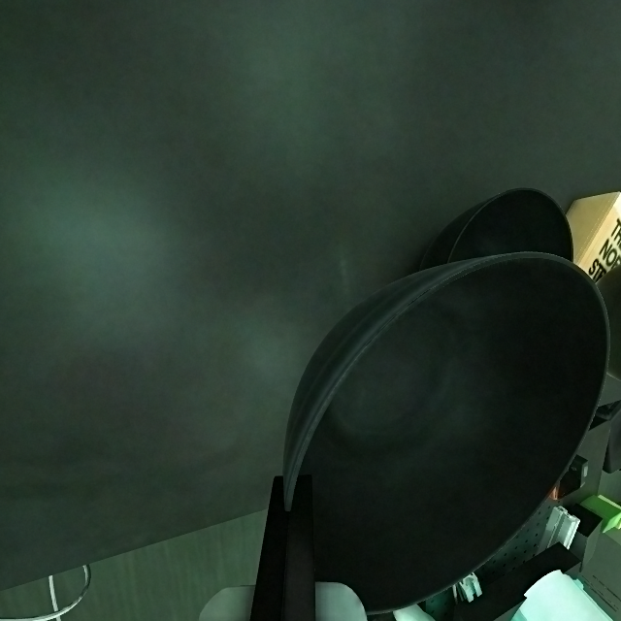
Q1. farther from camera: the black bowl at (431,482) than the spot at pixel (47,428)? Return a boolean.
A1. false

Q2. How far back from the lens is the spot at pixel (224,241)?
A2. 193 mm

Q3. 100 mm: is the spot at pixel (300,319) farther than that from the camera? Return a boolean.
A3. true

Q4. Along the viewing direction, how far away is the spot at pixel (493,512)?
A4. 135 mm

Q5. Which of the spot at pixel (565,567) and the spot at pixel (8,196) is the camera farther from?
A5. the spot at pixel (565,567)

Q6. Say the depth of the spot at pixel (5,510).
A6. 186 mm

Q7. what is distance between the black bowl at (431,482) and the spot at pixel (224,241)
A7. 244 mm

